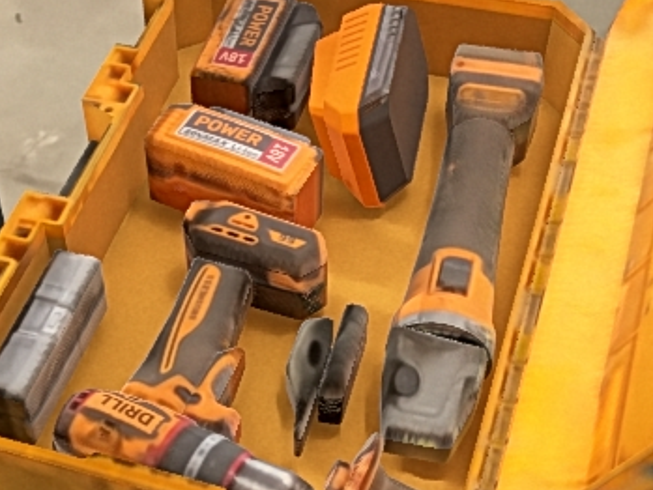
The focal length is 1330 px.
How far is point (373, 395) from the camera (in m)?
0.853
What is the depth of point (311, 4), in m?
1.026
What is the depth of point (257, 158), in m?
0.901
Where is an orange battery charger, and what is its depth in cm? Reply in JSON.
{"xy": [345, 101], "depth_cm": 90.8}
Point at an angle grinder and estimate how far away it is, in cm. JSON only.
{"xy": [421, 425], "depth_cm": 78.8}
